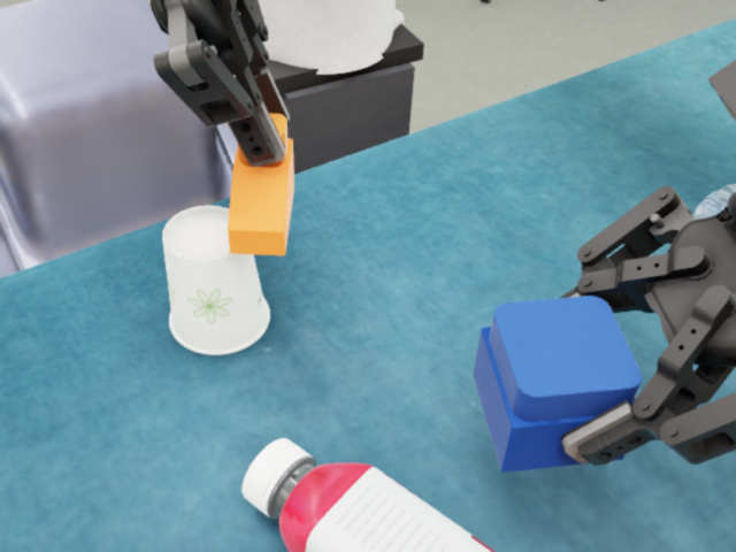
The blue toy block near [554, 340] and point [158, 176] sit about 55.4 cm from each other.
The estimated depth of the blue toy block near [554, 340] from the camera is 40.9 cm.
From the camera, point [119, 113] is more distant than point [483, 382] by 34.3 cm.
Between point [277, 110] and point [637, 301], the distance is 22.8 cm.
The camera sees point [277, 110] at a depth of 49.7 cm.
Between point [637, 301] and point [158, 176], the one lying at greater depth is point [158, 176].
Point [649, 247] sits 44.9 cm from the camera.
